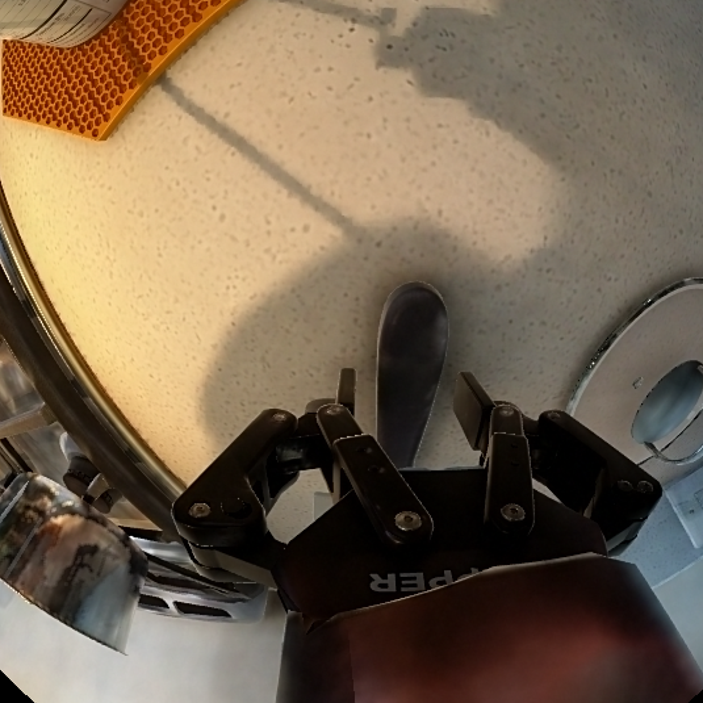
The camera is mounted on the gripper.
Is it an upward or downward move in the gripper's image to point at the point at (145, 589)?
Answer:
Camera frame says down.
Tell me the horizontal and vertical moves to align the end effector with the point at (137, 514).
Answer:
Needs 11.7 inches left and 9.6 inches down to point at the point at (137, 514).
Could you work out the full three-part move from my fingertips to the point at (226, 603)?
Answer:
6.3 inches left, 10.9 inches down and 0.5 inches forward in the gripper frame.
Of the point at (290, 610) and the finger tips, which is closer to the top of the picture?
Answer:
The finger tips are closer to the top edge than the point at (290, 610).
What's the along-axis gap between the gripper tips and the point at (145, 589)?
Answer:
1.1 inches from the fingertips.
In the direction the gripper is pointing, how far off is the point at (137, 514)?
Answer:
Looks like 3.6 inches.
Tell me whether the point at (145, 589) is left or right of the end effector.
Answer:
Left, I think.
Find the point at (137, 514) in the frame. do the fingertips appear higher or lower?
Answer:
In the frame, the fingertips appear higher than the point at (137, 514).
